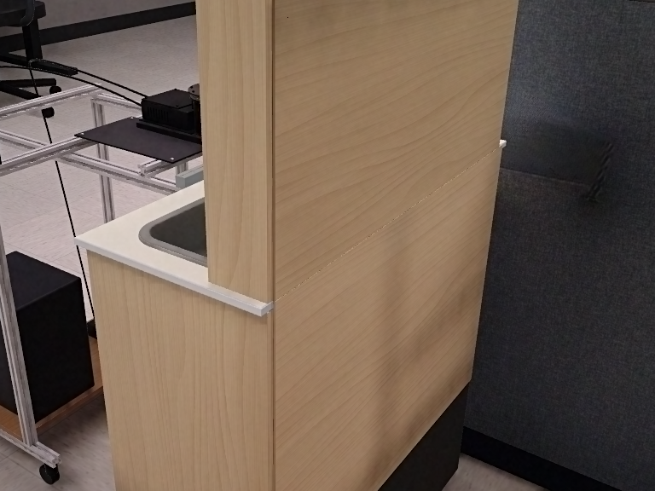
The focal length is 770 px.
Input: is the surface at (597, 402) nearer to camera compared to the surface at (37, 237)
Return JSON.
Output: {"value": true}
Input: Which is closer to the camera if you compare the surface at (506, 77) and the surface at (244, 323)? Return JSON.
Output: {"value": "surface at (244, 323)"}
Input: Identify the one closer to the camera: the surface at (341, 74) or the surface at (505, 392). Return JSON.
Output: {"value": "surface at (341, 74)"}
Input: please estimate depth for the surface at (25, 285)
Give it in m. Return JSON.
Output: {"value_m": 1.45}
